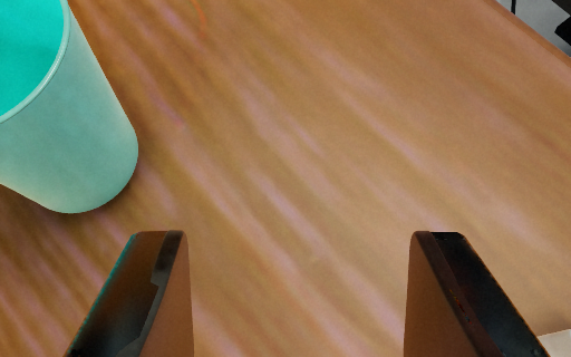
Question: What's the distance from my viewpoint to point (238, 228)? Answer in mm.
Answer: 186

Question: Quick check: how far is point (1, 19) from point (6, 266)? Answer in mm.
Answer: 74

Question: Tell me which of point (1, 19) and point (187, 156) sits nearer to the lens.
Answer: point (1, 19)

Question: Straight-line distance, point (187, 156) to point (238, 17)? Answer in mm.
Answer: 55

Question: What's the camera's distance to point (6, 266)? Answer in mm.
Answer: 188

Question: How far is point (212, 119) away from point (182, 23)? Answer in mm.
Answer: 40

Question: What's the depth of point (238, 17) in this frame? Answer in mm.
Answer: 215

